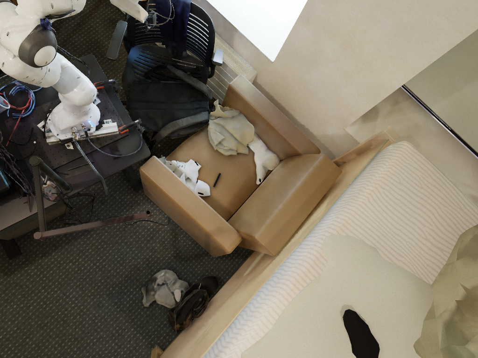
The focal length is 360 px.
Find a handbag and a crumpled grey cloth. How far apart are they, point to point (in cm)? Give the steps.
Handbag: at (178, 316), depth ~ 197.1 cm
Crumpled grey cloth: at (169, 297), depth ~ 215.8 cm
Gap across the image ~ 9.4 cm
Depth gap = 215.8 - 197.1 = 18.7 cm
Straight-line distance = sqrt(gap across the image**2 + depth gap**2) = sqrt(9.4**2 + 18.7**2) = 20.9 cm
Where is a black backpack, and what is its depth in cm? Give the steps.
Location: (153, 108)
Edge pixels: (129, 113), (210, 89)
Span in pixels = sqrt((210 - 129)**2 + (113 - 89)**2) = 84 px
True span ~ 48.5 cm
Distance = focal length * true span / span in pixels = 360 * 48.5 / 84 = 207.9 cm
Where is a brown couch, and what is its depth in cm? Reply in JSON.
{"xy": [208, 219], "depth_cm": 175.0}
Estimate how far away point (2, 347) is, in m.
1.98
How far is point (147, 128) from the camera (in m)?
1.98
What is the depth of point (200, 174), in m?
2.03
